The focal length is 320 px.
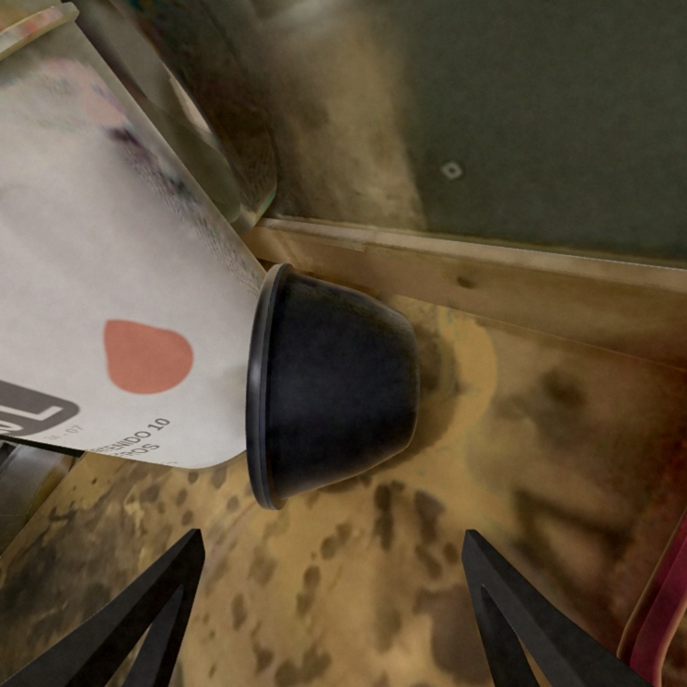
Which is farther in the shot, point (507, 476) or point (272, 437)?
point (507, 476)

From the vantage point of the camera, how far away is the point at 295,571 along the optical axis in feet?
0.712

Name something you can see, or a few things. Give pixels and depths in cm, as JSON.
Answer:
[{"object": "black pot", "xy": [321, 429], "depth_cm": 14.9}, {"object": "aluminium pot", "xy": [11, 486], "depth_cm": 110.5}]

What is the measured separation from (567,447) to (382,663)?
16.0cm

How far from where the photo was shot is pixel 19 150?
0.371 ft

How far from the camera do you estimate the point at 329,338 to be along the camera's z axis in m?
0.154

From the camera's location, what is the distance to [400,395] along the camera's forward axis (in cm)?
16.3

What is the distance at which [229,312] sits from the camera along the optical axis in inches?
8.26

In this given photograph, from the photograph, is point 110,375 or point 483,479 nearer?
point 110,375

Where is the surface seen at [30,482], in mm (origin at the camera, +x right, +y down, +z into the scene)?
(-1124, 496, 1151)

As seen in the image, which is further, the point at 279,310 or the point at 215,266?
the point at 215,266

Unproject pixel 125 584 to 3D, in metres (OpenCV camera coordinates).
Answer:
(-0.176, 0.194, 0.260)

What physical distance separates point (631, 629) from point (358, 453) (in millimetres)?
108

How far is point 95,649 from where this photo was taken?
6.5cm

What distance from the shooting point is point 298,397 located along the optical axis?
0.471 ft

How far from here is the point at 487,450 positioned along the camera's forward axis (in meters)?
0.209

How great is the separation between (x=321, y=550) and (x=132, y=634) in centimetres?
16.3

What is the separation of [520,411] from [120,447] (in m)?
0.265
